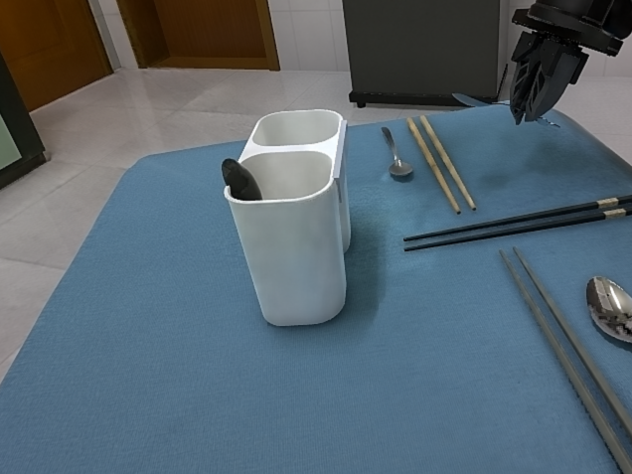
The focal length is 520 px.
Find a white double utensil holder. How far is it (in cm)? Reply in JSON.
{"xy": [305, 271], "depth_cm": 39.0}
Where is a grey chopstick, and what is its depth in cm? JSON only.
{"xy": [610, 439], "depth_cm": 31.1}
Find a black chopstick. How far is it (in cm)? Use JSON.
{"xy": [518, 219], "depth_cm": 51.2}
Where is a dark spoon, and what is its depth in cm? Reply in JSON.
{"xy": [234, 174], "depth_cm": 37.9}
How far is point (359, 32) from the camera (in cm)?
198.6
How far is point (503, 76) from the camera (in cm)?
215.2
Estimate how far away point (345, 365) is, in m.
0.39
